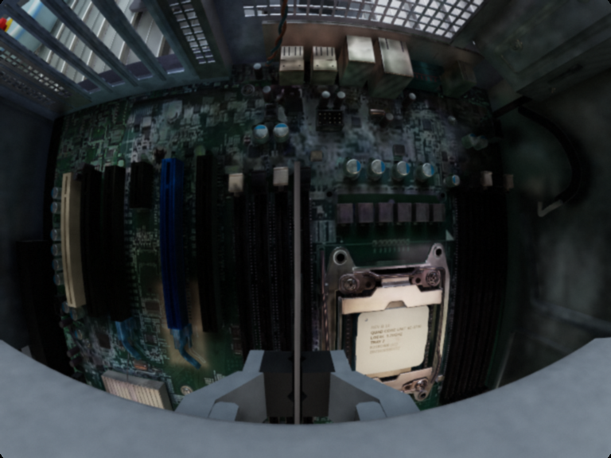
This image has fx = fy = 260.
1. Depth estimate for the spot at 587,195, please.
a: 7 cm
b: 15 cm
a
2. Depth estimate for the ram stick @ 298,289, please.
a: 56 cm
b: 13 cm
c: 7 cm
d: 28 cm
c
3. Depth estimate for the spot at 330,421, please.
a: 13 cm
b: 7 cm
a
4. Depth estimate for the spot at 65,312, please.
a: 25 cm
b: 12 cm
b
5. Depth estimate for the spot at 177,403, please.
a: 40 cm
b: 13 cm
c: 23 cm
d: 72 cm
b
